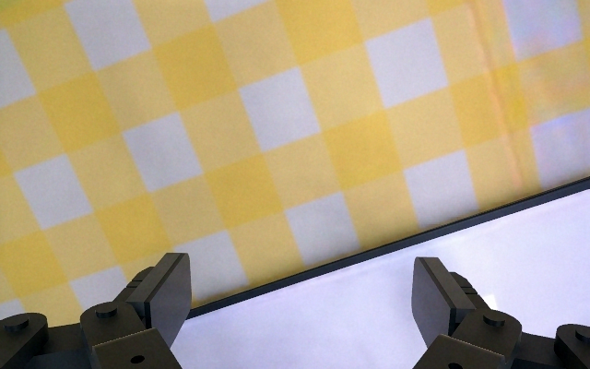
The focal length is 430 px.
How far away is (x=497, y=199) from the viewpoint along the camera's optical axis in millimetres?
187

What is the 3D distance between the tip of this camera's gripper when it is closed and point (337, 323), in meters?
0.059

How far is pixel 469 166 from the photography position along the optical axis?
18.4cm

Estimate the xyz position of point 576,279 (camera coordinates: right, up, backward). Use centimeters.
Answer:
(12.3, -4.2, -18.9)

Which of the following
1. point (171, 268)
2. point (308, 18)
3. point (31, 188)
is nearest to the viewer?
point (171, 268)

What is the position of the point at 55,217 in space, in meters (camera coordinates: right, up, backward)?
(-0.109, -0.015, -0.197)

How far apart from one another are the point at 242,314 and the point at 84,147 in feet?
0.337

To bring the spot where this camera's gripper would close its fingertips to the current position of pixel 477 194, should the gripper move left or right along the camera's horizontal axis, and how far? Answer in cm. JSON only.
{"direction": "right", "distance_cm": 7.7}

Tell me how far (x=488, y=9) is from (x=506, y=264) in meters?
0.106

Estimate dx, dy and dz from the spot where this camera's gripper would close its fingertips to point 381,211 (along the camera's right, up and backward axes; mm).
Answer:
(36, 21, -38)

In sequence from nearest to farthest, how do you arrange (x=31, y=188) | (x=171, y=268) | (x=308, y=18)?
(x=171, y=268) → (x=308, y=18) → (x=31, y=188)

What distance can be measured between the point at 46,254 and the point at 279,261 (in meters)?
0.109

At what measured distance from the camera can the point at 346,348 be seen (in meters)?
0.202

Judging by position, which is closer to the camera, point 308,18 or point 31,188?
point 308,18

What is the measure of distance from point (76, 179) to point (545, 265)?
209 mm

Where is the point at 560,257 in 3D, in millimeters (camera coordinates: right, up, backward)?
(115, -32, -187)

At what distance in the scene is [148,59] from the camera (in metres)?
0.179

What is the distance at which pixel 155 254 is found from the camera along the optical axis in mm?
200

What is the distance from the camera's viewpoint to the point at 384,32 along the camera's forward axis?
17.3cm

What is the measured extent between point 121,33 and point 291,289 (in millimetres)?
131

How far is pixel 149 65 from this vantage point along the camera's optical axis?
179 mm

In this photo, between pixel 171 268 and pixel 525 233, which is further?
pixel 525 233

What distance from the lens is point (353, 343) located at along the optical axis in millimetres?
201

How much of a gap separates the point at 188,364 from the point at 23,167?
0.388 ft

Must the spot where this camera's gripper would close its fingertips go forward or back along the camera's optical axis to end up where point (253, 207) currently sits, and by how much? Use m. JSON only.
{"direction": "forward", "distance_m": 0.040}

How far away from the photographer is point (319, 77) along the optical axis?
0.178 metres
